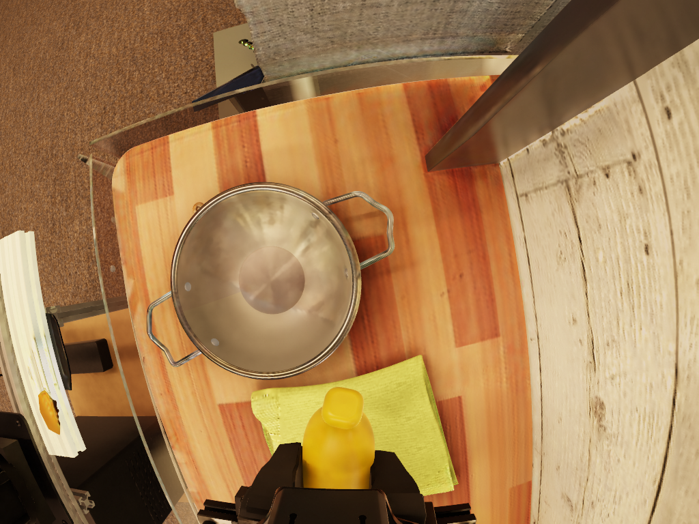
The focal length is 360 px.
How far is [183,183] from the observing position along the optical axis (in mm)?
196

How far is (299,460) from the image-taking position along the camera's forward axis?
127mm

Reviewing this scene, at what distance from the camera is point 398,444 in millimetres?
188

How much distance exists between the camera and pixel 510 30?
19.5cm

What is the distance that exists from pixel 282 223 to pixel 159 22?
3.099ft

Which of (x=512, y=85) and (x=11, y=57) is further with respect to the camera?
(x=11, y=57)

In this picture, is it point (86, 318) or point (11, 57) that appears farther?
point (11, 57)

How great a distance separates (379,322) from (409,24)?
0.181m

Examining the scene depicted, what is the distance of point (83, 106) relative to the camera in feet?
2.358

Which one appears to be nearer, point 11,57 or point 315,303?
point 315,303

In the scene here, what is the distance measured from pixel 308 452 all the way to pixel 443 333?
10.6 centimetres

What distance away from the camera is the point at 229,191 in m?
0.166

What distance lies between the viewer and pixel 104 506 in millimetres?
320

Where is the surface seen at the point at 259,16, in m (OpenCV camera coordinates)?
(-0.047, -0.129, 0.152)

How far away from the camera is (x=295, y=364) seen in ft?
0.560

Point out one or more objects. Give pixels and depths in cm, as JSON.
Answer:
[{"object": "silver metal vessel", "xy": [247, 308], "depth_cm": 19.6}]

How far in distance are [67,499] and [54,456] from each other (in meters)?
0.050

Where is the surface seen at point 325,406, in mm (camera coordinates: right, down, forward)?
(-8, 47, 109)
